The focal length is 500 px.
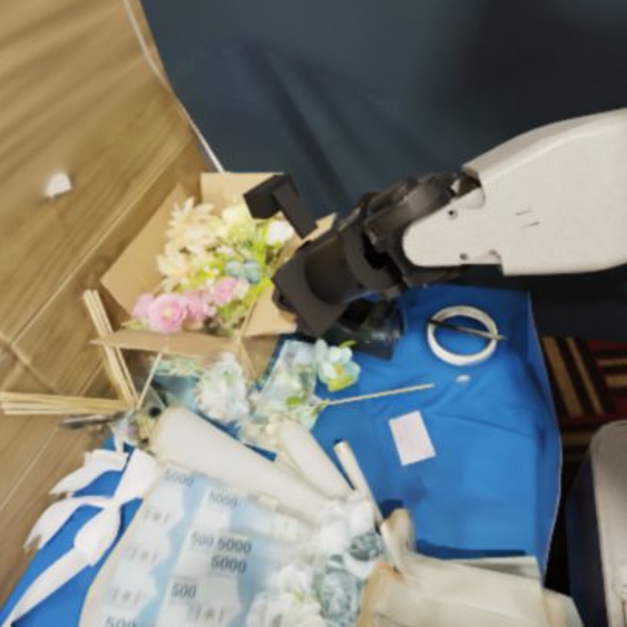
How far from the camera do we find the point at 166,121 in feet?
2.331

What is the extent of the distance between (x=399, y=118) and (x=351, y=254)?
0.396m

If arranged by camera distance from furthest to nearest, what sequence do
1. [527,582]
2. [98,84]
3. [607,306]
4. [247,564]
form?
[607,306], [98,84], [247,564], [527,582]

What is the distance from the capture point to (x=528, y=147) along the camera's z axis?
0.285m

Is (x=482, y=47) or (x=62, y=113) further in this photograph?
(x=482, y=47)

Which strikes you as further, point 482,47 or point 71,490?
point 71,490

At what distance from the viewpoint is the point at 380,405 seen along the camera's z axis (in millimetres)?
654

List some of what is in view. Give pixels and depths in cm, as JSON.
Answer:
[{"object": "white ribbon", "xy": [88, 538], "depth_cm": 61.7}, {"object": "white artificial flower", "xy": [230, 402], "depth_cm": 63.6}]

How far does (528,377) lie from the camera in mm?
639

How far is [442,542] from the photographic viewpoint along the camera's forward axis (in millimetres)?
546

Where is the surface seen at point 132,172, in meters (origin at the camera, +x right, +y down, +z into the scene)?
(-0.243, -0.197, 0.663)

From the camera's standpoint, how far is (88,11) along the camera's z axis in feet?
1.810

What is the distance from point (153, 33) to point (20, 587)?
0.682 m

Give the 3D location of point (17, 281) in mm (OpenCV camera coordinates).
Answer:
(-307, -40, 535)

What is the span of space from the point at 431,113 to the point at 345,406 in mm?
419

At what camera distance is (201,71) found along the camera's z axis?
0.682 m

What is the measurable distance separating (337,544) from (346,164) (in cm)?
51.8

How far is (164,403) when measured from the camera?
28.18 inches
